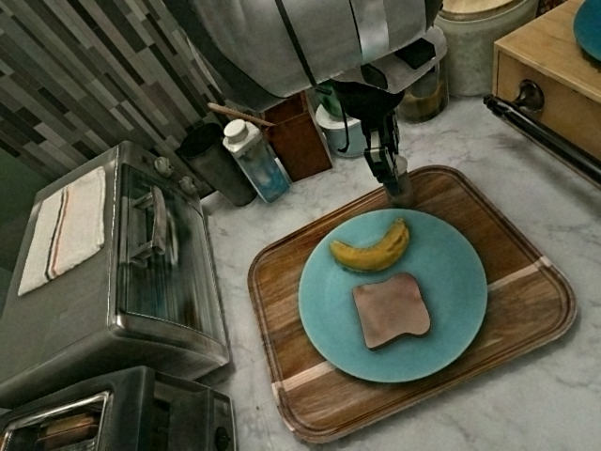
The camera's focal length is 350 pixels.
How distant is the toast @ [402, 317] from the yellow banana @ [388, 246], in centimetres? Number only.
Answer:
10.2
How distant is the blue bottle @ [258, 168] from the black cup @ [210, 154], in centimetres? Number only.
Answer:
8.7
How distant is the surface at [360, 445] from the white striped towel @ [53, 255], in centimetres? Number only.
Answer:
47.6
